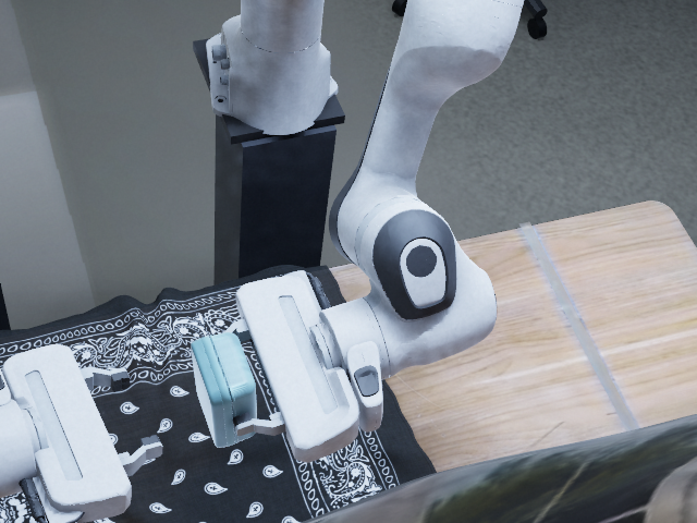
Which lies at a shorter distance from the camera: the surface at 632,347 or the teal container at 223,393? the teal container at 223,393
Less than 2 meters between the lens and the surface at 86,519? yes
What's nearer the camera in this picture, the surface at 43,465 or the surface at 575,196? the surface at 43,465
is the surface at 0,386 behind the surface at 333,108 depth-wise no
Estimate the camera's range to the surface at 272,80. approx. 1.64 meters
